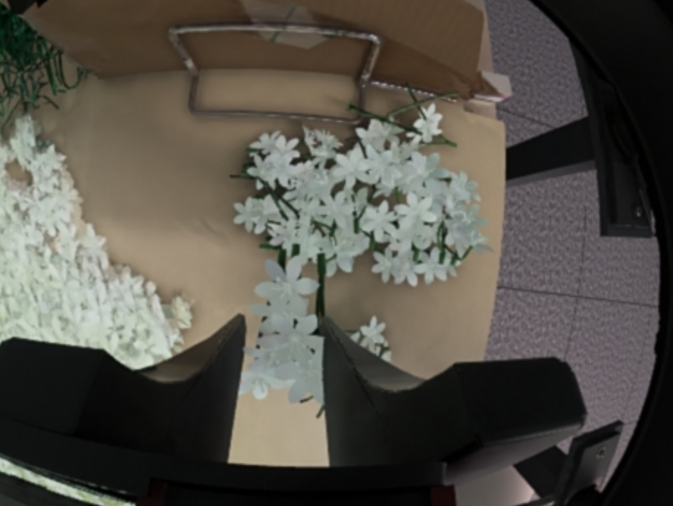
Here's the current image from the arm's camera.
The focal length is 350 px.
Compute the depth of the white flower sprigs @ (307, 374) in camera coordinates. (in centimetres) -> 13.6
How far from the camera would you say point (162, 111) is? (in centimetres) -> 25.5
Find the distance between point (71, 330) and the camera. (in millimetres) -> 218
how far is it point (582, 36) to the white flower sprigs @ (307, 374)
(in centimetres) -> 14.1
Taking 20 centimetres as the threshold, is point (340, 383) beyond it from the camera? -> no
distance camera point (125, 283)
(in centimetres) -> 24.6
